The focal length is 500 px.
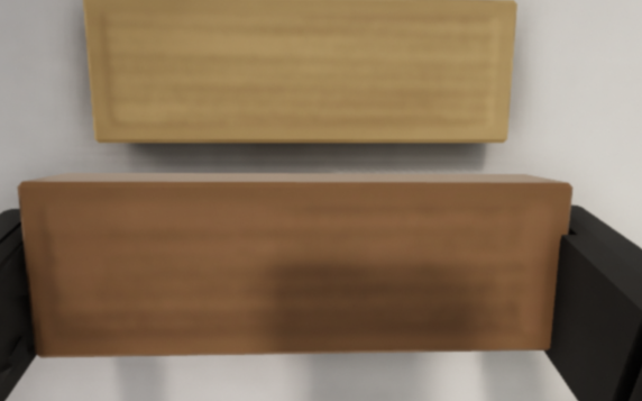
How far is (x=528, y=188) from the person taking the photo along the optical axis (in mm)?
60

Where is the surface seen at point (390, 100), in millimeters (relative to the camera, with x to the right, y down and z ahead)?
(11, -16, 80)

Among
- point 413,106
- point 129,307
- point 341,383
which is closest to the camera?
point 129,307

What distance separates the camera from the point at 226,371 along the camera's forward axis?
0.326 feet

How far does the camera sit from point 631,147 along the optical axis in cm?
9.7

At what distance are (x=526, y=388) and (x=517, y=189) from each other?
0.205ft

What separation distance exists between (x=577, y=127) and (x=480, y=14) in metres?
0.033

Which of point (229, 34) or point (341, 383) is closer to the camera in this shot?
point (229, 34)

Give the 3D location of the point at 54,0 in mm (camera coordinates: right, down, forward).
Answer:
(-46, -35, 88)

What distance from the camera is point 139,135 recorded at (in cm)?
7.9

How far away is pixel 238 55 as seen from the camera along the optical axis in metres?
0.078

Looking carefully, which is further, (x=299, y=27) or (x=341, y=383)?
(x=341, y=383)

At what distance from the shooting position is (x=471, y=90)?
0.080 m

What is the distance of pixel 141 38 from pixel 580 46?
7.7cm

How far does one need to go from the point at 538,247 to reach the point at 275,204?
0.033 m

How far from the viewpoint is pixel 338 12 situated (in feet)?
0.254

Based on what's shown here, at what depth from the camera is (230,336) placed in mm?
61
